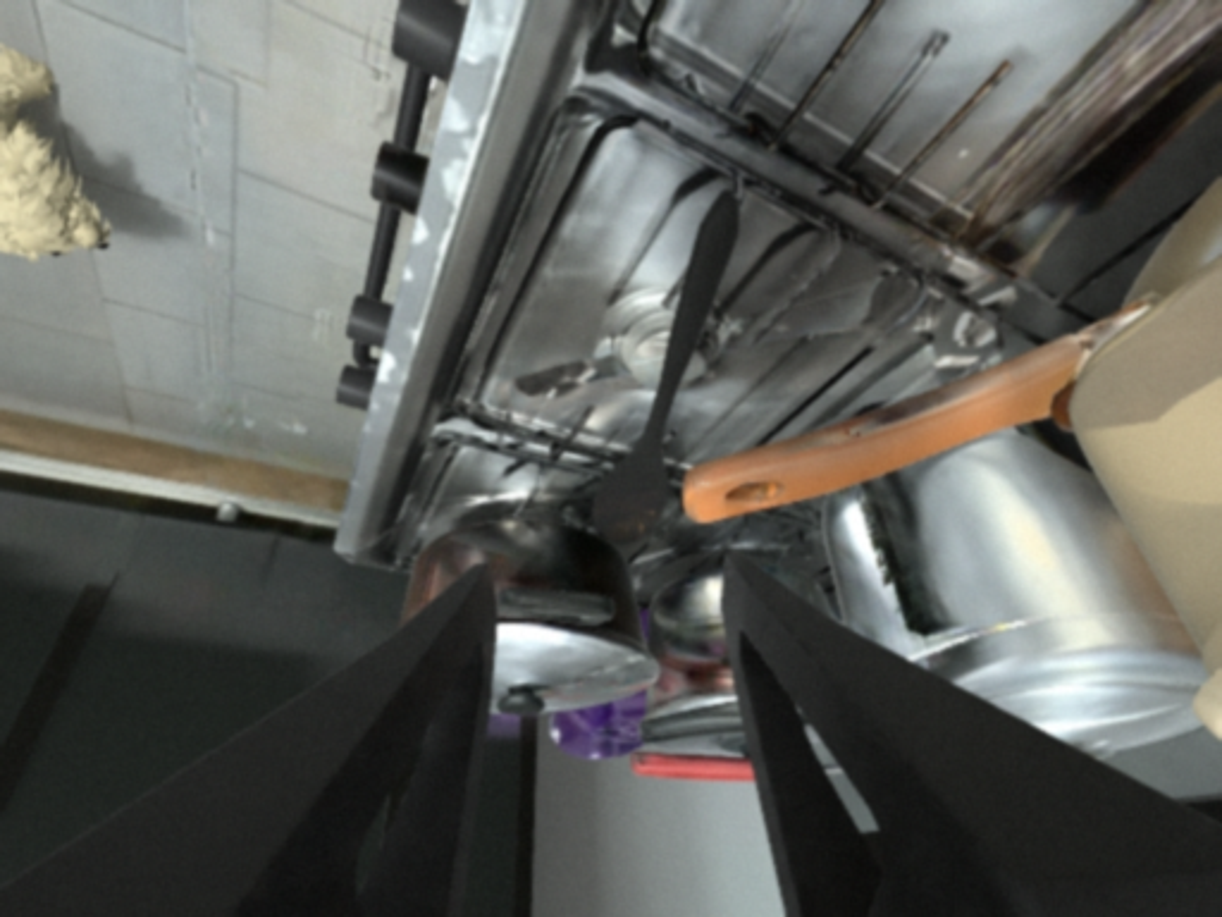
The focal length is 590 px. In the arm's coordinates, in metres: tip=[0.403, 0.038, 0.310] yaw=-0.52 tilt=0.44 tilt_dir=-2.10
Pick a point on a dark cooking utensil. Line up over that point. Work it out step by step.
Dark cooking utensil: pixel (626, 512)
Going straight down, the gripper lands at: (589, 72)
Gap right in the image: about 0.017 m
Gap up in the image: about -0.287 m
Image right, in the arm's axes = (cos(yaw), sin(yaw)) = (cos(-0.52), sin(-0.52)) = (0.868, -0.497)
Image up, in the arm's axes = (-sin(yaw), cos(yaw)) = (0.497, 0.868)
Move = gap right * image right + gap up * image up = 0.017 * (0.868, -0.497) + (-0.287) * (0.497, 0.868) = (-0.128, -0.258) m
Goal = tip + move = (0.403, 0.038) + (-0.128, -0.258) = (0.275, -0.220) m
Length of the move = sqrt((-0.128)^2 + (-0.258)^2) = 0.288 m
Lined up before moving (within 0.02 m)? 0.288 >= 0.02, so no
